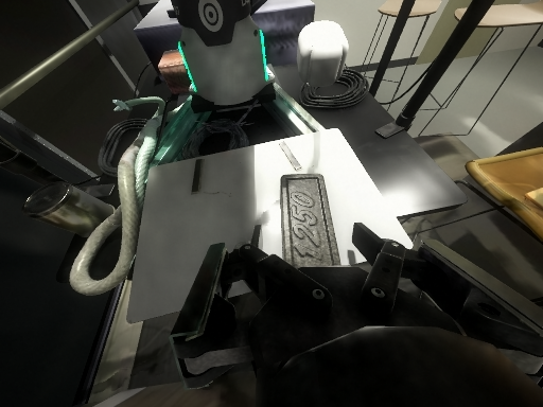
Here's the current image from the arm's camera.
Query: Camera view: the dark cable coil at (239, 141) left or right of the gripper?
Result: Left.
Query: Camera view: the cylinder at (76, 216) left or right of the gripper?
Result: Left.
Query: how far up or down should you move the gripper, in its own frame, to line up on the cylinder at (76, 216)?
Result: 1.5 cm down.
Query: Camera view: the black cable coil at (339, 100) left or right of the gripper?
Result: Right.
